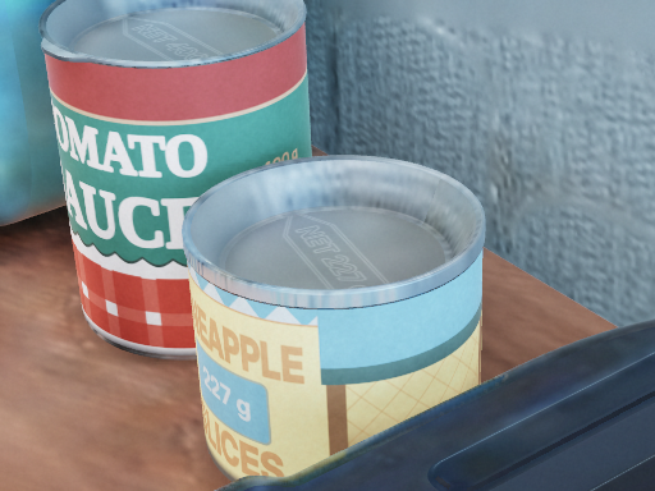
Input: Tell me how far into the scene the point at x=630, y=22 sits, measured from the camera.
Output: 35.6 cm
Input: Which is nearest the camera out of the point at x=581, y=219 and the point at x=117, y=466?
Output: The point at x=117, y=466
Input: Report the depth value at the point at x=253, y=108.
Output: 34.8 cm
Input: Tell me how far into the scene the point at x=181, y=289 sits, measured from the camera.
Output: 36.5 cm
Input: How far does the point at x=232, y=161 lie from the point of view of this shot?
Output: 35.1 cm
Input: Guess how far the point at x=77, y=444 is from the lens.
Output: 34.8 cm
